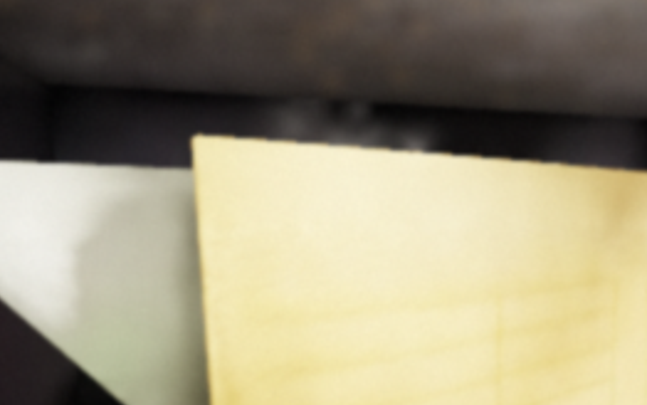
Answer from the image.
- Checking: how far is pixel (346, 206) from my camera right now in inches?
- 3.5 in
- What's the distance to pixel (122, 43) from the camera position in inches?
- 7.1 in
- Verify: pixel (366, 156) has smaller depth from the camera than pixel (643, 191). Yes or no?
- Yes
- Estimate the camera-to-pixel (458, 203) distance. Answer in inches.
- 3.9 in
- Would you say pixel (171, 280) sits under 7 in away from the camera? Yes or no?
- Yes
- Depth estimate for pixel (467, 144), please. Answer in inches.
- 9.5 in
